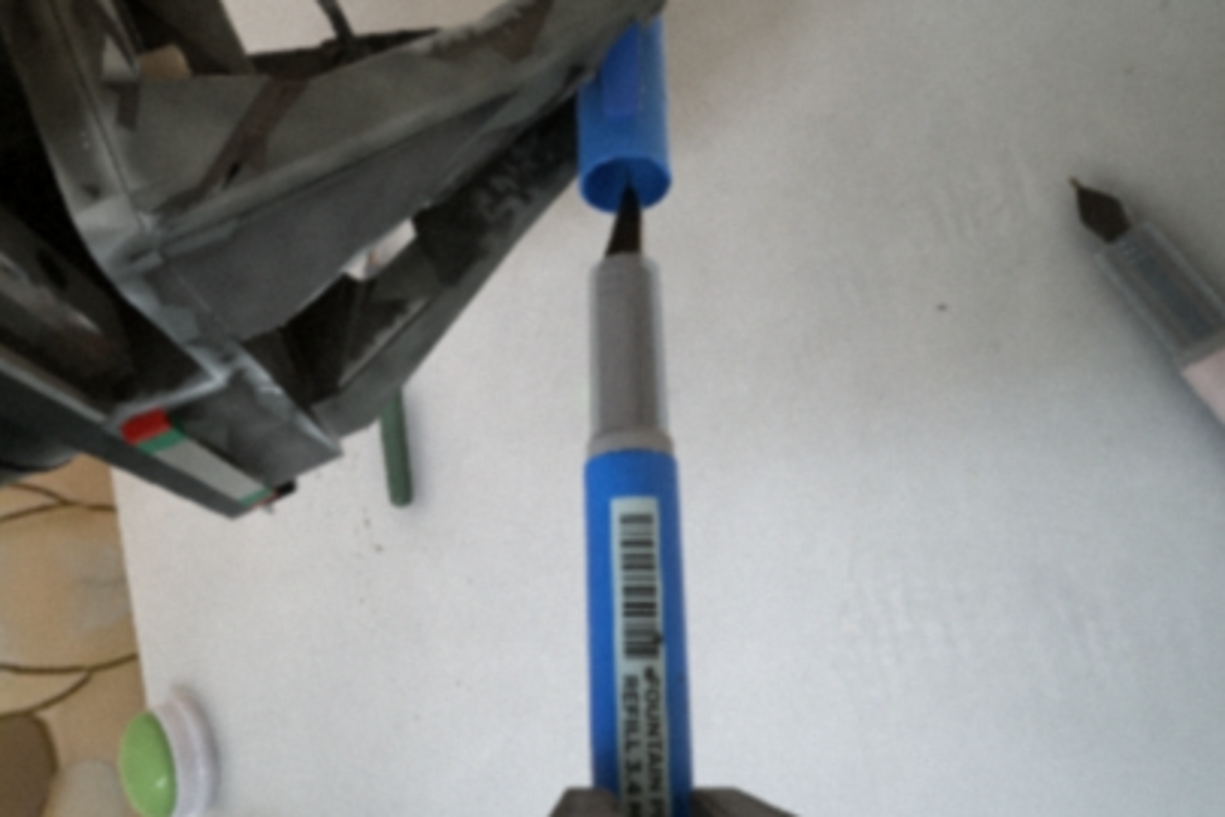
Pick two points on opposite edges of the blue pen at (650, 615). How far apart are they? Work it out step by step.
True size ≈ 1.2 cm
Opposite edges: (587, 618), (686, 614)
Size in the image = sqrt((686 - 587)^2 + (618 - 614)^2) = 99 px
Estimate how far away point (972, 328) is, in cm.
16.6
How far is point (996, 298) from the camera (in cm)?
16.2
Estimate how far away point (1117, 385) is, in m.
0.149
